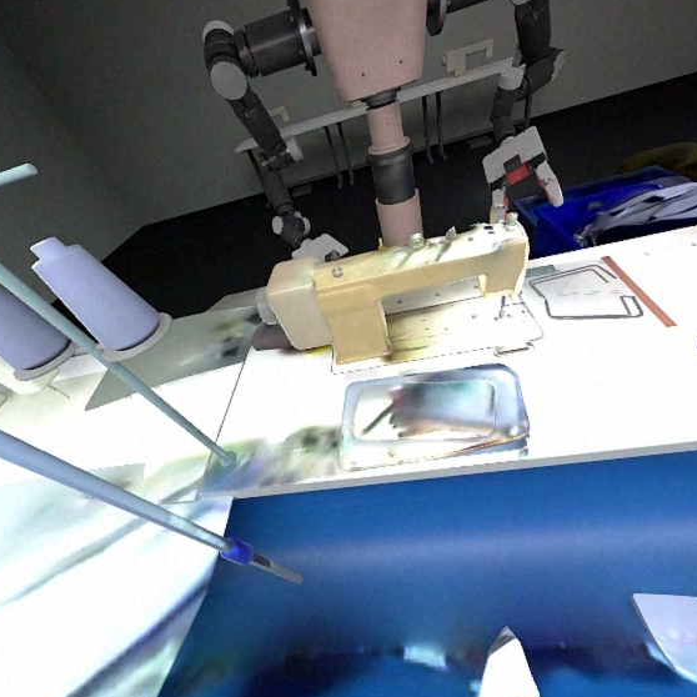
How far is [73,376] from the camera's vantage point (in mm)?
1030

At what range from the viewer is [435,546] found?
24.45 inches

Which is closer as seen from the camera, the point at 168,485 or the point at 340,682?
the point at 340,682

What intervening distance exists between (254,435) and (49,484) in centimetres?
46.9

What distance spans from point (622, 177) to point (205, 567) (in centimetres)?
247.1

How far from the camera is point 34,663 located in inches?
18.37

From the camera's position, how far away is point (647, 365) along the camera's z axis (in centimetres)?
52.0

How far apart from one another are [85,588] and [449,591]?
0.623 metres

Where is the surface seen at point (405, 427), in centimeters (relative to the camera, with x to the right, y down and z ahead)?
(10.4, 14.2, 53.9)

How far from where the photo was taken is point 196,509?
596 mm

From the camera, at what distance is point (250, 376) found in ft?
2.606

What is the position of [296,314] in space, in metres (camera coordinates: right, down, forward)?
(-0.102, -0.068, 0.627)

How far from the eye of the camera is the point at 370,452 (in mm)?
546

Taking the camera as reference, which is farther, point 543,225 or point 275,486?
point 543,225

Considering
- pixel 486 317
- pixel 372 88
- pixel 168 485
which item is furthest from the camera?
pixel 372 88

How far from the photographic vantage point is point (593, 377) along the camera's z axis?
1.748ft

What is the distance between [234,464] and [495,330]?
0.623 m
